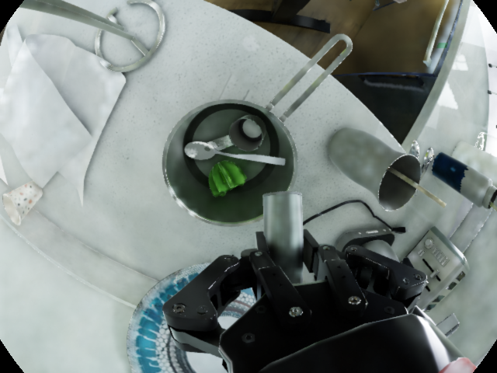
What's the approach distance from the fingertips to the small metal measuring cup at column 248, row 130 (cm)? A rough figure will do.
About 16 cm.
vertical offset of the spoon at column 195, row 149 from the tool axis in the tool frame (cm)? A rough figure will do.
The gripper should go 8 cm up.
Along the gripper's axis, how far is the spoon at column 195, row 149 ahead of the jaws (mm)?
Roughly 171 mm.
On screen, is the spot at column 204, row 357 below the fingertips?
Yes.
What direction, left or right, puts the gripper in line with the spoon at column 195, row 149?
Should be left.
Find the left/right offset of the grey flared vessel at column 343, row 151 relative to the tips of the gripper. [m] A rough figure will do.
0.12 m to the right, more or less.
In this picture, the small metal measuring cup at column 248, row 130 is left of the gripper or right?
Easy: left.
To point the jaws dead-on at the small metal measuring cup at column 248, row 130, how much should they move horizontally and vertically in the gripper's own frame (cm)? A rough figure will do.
Shift 2 cm to the left and 11 cm up.
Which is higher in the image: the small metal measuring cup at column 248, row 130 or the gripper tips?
The small metal measuring cup at column 248, row 130 is higher in the image.
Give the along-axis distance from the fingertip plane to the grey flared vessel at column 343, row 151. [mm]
133 mm forward.
